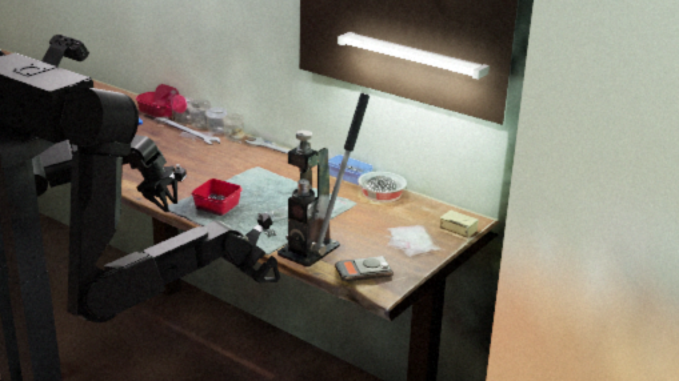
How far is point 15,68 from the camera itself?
1975 millimetres

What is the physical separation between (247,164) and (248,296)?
72.5 cm

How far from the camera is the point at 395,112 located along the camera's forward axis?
9.199ft

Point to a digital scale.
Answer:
(358, 272)

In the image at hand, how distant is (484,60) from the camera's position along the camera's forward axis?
2551 millimetres

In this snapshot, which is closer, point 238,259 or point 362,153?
point 238,259

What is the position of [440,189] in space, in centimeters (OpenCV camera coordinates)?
(30.7, -0.2, 280.2)

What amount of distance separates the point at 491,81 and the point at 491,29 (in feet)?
0.477

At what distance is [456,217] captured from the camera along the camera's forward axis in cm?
264.8

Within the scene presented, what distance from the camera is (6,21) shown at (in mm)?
3907

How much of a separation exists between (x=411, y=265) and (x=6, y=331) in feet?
3.367

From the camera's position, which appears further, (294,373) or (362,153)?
(294,373)

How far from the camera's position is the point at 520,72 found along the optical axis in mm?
2505

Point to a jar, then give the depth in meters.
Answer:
[182,111], 3.260 meters

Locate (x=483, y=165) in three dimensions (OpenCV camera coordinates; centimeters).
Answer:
(41.7, -7.1, 268.1)

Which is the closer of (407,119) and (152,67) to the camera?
(407,119)

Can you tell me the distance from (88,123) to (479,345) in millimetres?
1553

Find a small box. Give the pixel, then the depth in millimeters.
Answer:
(459, 231), 2625 millimeters

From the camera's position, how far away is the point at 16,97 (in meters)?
1.953

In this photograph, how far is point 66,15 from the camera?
3.650 metres

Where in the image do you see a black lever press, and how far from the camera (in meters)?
(300, 156), 2.351 meters

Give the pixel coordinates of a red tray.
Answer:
[203, 191]
